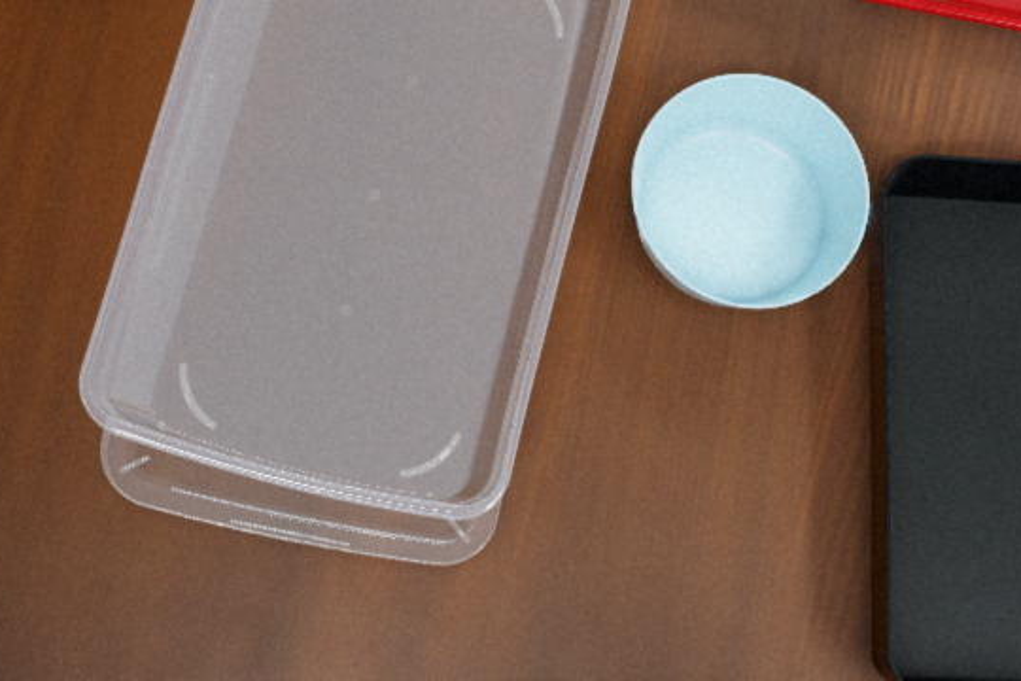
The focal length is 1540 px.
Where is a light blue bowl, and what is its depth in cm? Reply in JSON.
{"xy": [770, 148], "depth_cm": 80.5}
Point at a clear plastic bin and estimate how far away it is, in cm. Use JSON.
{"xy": [312, 258], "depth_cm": 75.5}
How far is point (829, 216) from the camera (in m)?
0.791
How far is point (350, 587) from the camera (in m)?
0.739
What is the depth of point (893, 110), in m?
0.823
